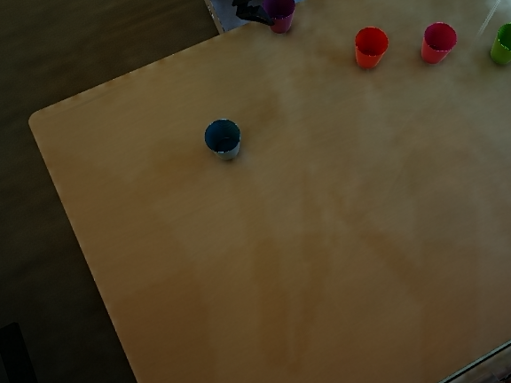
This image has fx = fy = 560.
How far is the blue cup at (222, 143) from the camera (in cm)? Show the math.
Real size: about 8.5 cm
Edge pixels: (222, 119), (222, 158)
Apparent size = 158 - 119 = 39 px
Depth = focal length * real size / apparent size = 560 * 8.5 / 39 = 122.1 cm
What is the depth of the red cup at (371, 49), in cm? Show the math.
Real size: about 9.6 cm
Edge pixels: (371, 27), (371, 68)
Apparent size = 68 - 27 = 41 px
Depth = focal length * real size / apparent size = 560 * 9.6 / 41 = 131.1 cm
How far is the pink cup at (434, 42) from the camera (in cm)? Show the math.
Real size: about 9.6 cm
Edge pixels: (422, 55), (451, 26)
Apparent size = sqrt((451 - 422)^2 + (55 - 26)^2) = 41 px
Depth = focal length * real size / apparent size = 560 * 9.6 / 41 = 131.1 cm
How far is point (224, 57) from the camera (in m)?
1.356
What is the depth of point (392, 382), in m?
1.128
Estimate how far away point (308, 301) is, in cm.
117.4
